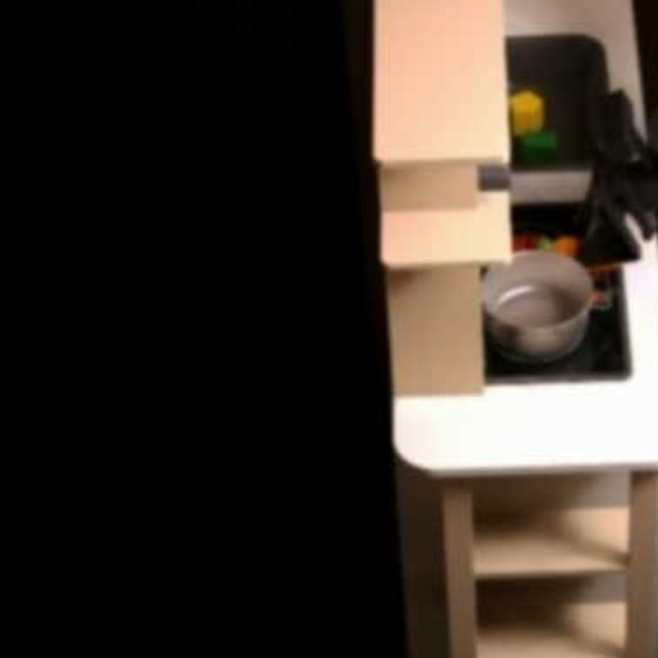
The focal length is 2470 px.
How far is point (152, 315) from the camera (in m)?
3.491
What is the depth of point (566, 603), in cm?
285.8
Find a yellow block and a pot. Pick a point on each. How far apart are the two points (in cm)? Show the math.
Yellow block: at (528, 110), depth ≈ 296.6 cm
Pot: at (533, 324), depth ≈ 267.3 cm
Gap across the image ≈ 25.2 cm
Depth gap = 296.6 - 267.3 = 29.3 cm
Distance = √(gap across the image² + depth gap²) = √(25.2² + 29.3²) = 38.6 cm
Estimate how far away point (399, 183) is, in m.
2.394
